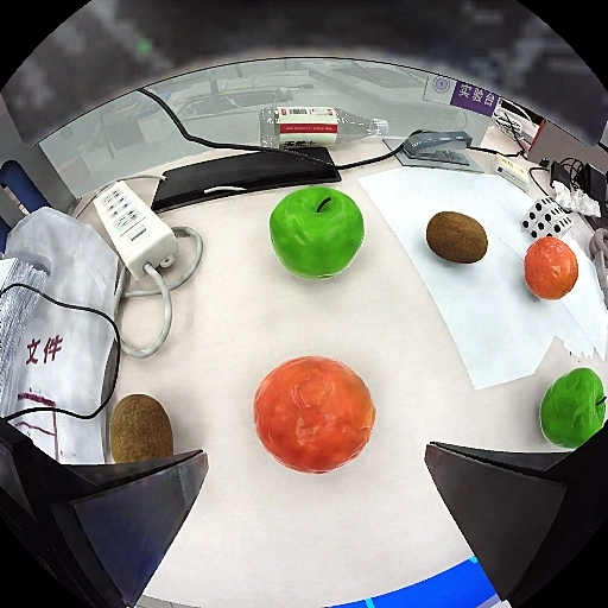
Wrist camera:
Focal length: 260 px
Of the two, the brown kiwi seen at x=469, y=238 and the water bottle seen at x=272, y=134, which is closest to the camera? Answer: brown kiwi
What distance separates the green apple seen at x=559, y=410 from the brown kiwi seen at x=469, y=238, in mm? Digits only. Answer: 186
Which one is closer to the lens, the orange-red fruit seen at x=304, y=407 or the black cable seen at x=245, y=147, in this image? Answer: orange-red fruit
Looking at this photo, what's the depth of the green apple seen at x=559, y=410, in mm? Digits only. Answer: 128
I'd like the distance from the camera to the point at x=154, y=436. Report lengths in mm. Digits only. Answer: 136
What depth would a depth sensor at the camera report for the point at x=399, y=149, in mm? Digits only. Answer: 337
